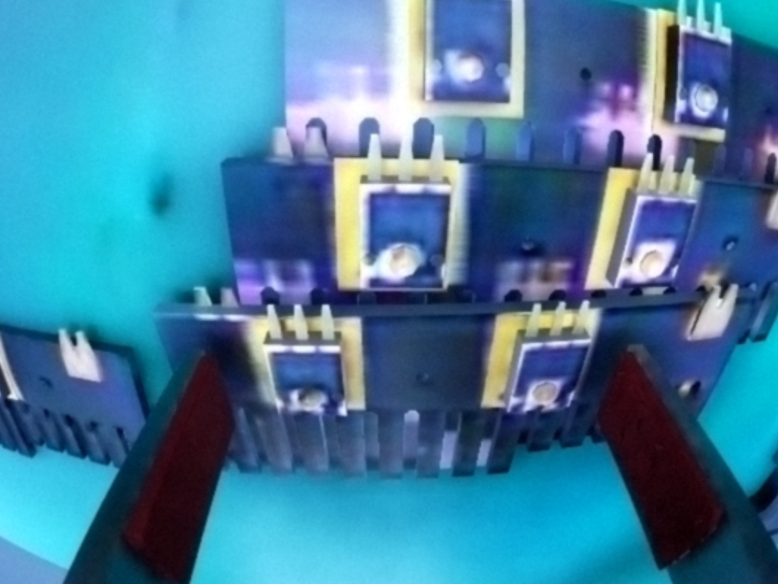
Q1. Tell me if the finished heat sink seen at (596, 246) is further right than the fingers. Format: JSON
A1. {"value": true}

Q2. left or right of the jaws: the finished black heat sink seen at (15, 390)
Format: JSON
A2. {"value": "left"}

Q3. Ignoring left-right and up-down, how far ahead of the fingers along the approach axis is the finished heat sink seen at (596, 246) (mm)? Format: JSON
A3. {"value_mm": 12}

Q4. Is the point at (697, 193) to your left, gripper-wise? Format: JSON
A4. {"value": false}

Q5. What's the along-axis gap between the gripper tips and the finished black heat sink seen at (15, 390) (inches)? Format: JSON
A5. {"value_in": 0.4}

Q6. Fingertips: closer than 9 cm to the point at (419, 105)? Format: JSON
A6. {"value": true}

